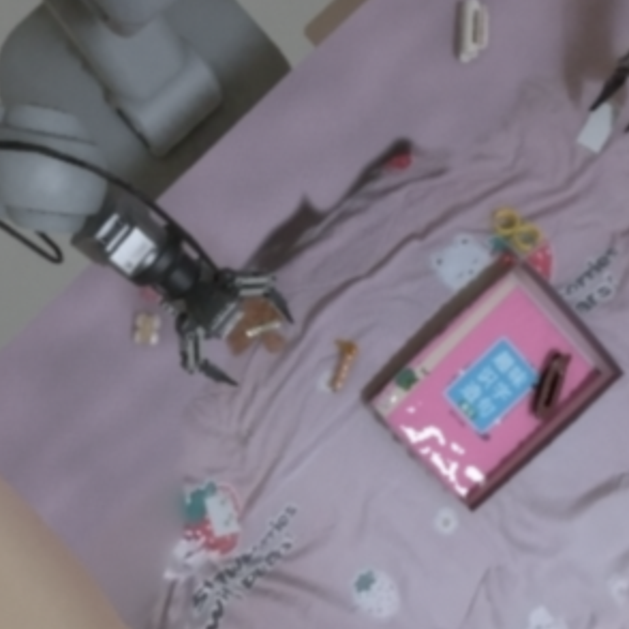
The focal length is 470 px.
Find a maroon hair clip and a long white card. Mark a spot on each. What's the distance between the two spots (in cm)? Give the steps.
Maroon hair clip: at (544, 405), depth ~ 73.0 cm
Long white card: at (593, 142), depth ~ 73.1 cm
Offset across the image ~ 41.8 cm
Depth offset = 73.1 - 73.0 = 0.1 cm
Total distance = sqrt(offset across the image**2 + depth offset**2) = sqrt(41.8**2 + 0.1**2) = 41.8 cm
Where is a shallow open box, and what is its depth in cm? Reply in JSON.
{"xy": [535, 448], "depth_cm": 72.7}
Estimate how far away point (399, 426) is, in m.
0.742
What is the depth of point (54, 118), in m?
0.361
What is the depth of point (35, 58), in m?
1.033
